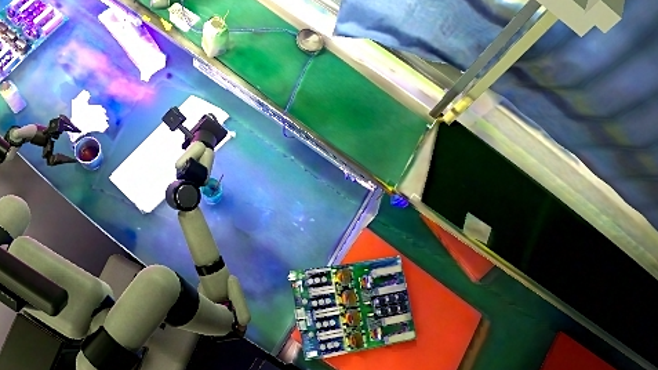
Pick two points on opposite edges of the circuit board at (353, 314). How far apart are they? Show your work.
True span ≈ 25.8 cm
Opposite edges: (343, 263), (360, 350)
Span in the image = √((360 − 343)² + (350 − 263)²) = 89 px
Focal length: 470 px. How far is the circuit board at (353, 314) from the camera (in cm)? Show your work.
Distance from the camera = focal length × true span ÷ span in the image = 470 × 25.8 ÷ 89 = 136.2 cm
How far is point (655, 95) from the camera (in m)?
0.951
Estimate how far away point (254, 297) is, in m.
1.264
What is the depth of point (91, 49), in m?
1.381
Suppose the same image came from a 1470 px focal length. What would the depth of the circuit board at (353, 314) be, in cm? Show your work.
Distance from the camera = focal length × true span ÷ span in the image = 1470 × 25.8 ÷ 89 = 426.1 cm
